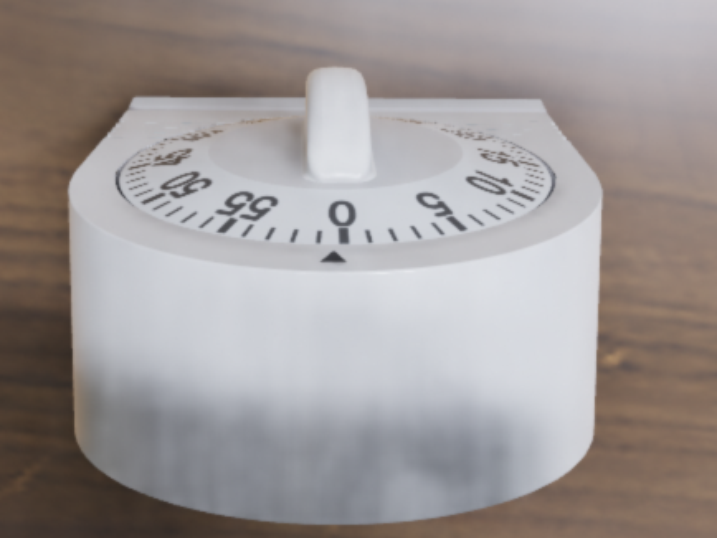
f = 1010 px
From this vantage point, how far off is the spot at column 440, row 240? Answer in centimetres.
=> Its depth is about 12.3 centimetres.
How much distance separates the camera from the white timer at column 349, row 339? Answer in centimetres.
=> About 11.5 centimetres from the camera.
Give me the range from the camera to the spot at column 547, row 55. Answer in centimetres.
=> Close to 19.4 centimetres.
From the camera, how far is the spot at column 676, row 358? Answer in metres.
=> The camera is 0.207 metres from the spot at column 676, row 358.
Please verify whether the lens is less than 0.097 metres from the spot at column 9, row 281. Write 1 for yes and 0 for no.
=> 0
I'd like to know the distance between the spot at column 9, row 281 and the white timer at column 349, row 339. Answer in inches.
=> They're about 4.4 inches apart.
